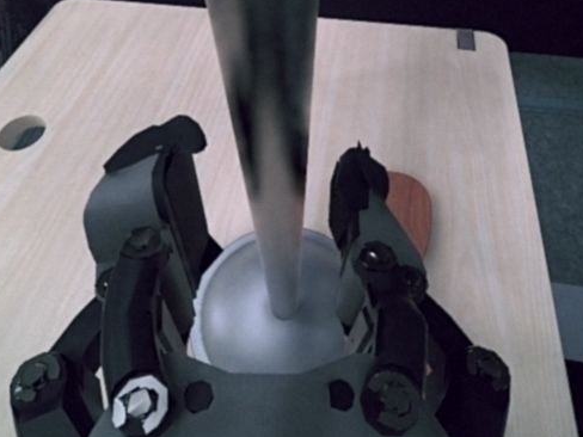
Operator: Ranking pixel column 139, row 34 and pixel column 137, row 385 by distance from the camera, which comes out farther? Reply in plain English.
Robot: Probably pixel column 139, row 34.
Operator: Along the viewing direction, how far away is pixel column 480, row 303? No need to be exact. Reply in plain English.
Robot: Around 29 centimetres.
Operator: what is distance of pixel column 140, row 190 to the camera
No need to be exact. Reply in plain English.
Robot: Roughly 8 centimetres from the viewpoint.
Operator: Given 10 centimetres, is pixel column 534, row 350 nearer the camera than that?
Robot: No.
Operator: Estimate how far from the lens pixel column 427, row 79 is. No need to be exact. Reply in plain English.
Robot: Around 41 centimetres.
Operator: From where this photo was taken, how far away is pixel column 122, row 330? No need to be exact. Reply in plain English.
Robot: Looks like 6 centimetres.
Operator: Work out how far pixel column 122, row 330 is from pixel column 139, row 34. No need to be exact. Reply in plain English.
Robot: Around 50 centimetres, point to point.
